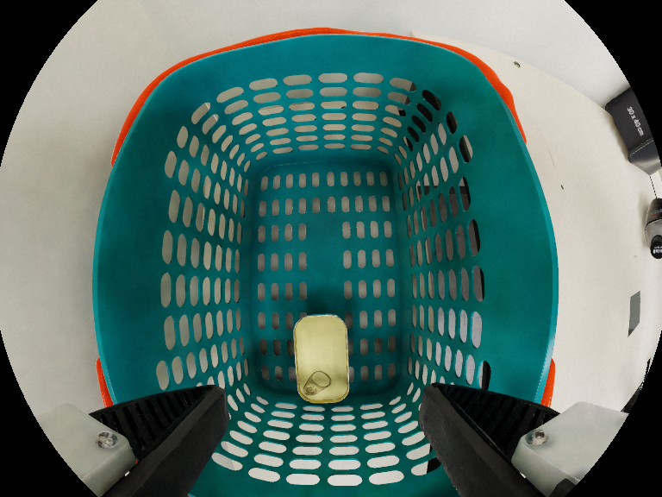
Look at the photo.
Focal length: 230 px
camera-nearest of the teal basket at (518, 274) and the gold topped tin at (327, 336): the teal basket
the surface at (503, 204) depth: 12cm
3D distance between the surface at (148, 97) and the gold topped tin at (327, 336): 27cm
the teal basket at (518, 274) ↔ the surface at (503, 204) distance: 4cm
